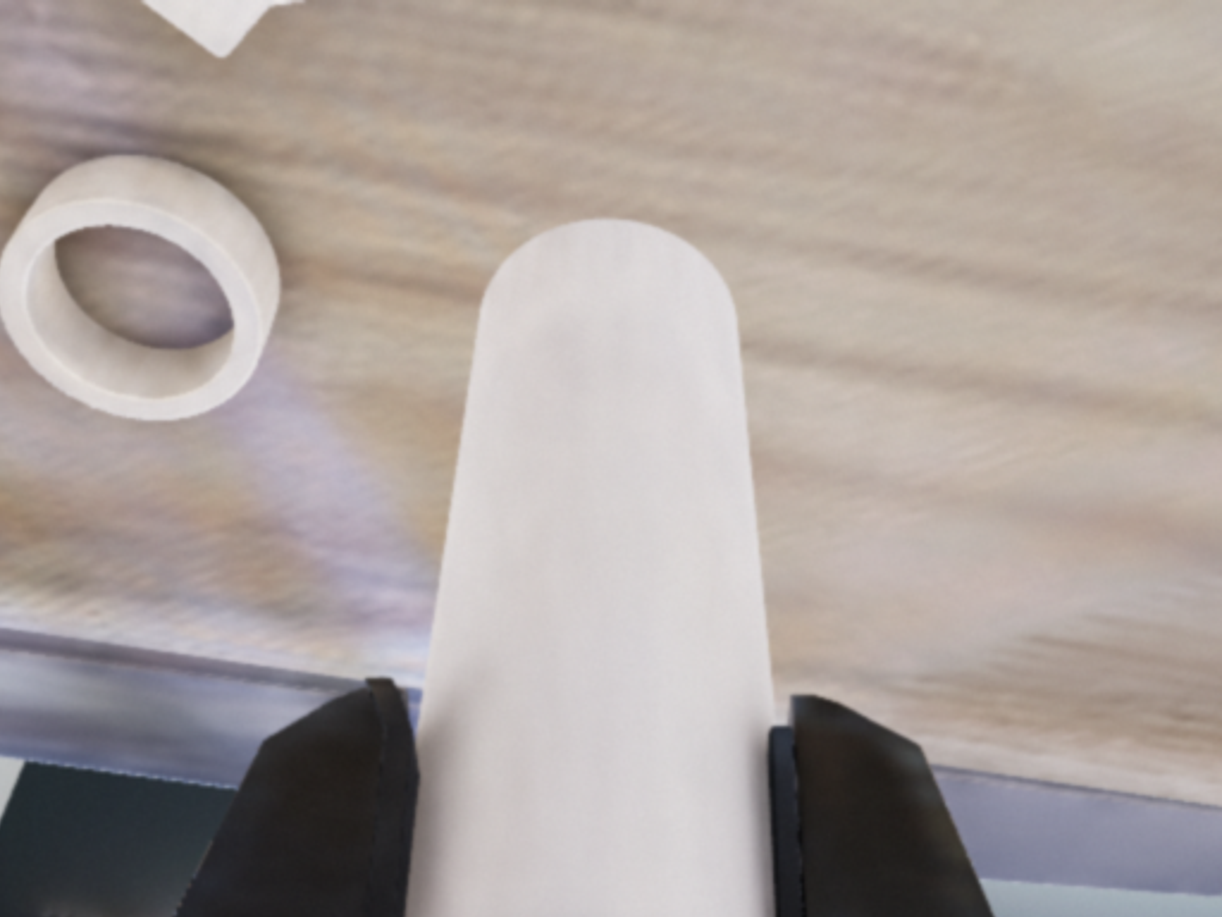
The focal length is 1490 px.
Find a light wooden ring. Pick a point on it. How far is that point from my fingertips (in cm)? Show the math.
Where the fingertips would meet: at (591, 794), depth ≈ 12.1 cm
Light wooden ring: at (130, 373), depth ≈ 25.6 cm
Ahead = object depth - fingertip depth = 25.6 - 12.1 = 13.5 cm
Right of the fingertips ≈ -8.2 cm
Down from the fingertips ≈ -4.3 cm
Total distance = √(ahead² + right² + down²) = √(13.5² + (-8.2)² + (-4.3)²) = 16.4 cm
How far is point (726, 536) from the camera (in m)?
0.131
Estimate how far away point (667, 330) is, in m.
0.150
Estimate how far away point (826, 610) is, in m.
0.301
